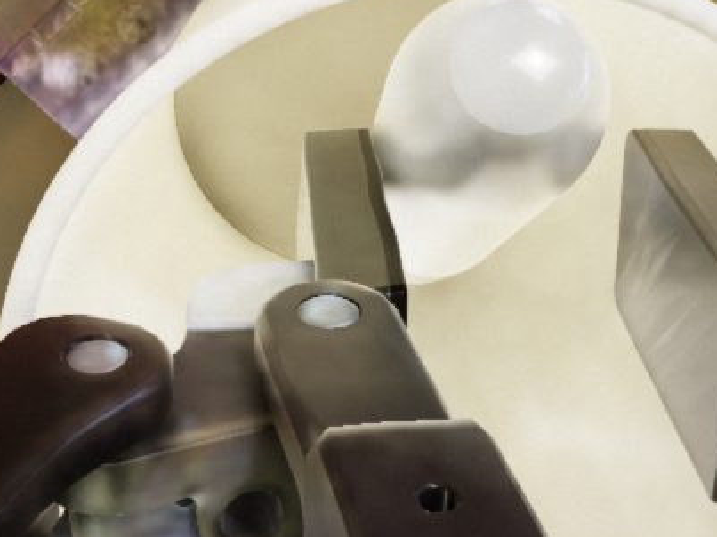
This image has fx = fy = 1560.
what correction lines the end effector up with the point at <641, 70>? horizontal and vertical
A rough figure will do. Answer: 0.02 meters to the right and 0.01 meters up.
how far is the point at <641, 70> in front of gripper along the direction its pointing
A rough figure will do. Answer: 0.03 meters.
